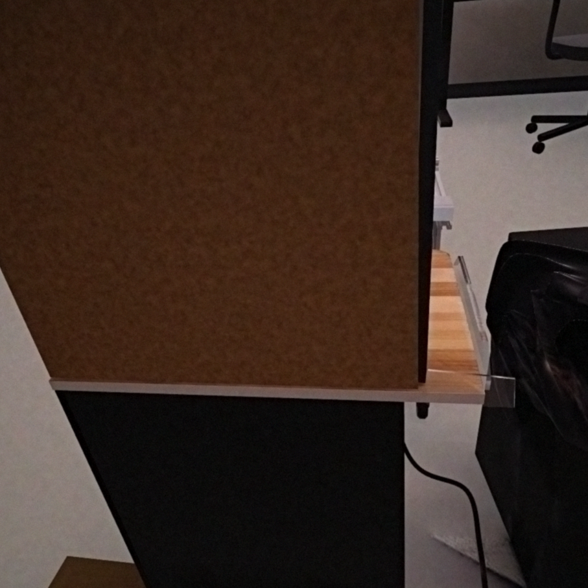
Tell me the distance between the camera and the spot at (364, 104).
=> 11.8 in
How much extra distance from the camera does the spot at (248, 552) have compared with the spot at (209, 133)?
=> 10.5 in
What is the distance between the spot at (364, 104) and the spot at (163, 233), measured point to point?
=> 6.7 in
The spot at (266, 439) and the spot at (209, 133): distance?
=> 11.4 in
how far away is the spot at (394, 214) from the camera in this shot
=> 13.3 in
